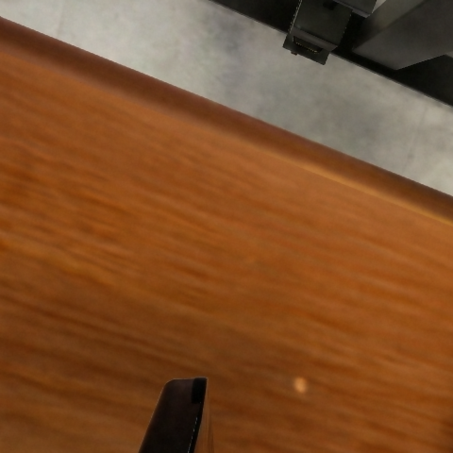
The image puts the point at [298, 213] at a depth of 17.5 centimetres.
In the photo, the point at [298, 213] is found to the left of the gripper.
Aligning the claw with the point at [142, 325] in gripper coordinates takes 6.6 centimetres to the left and 3.1 centimetres down.
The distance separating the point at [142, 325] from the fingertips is 11.1 centimetres.
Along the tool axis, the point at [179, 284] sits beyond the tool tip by 8.7 centimetres.
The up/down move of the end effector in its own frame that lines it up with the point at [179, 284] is 1.7 centimetres down.
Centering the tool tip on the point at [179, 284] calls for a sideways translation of 5.3 centimetres to the left.
